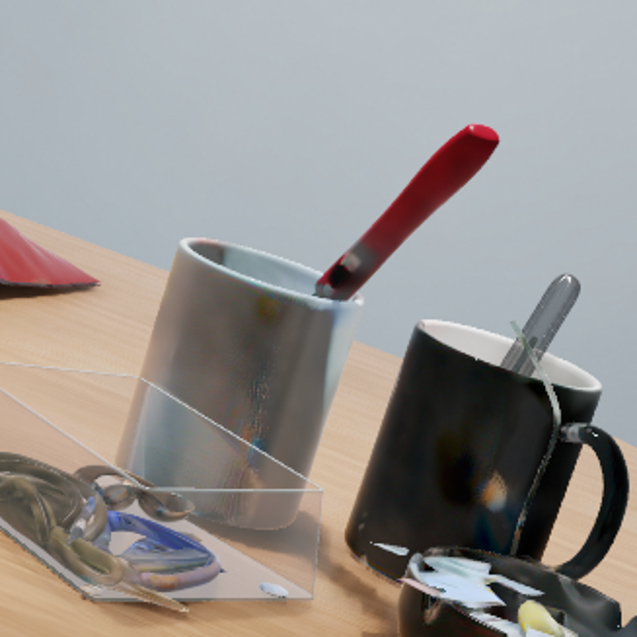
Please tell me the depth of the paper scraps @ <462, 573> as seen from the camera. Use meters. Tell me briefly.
Depth: 0.629 m.

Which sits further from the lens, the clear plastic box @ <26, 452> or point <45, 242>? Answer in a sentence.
Point <45, 242> is further.

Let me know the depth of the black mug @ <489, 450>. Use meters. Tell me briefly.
Roughly 0.660 m.

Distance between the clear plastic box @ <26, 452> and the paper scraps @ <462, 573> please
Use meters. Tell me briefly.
0.163 m or so.

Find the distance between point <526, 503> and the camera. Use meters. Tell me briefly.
0.661 m, roughly.

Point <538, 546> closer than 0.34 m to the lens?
no

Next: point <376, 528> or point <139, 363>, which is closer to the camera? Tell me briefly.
Point <376, 528>, it seems.

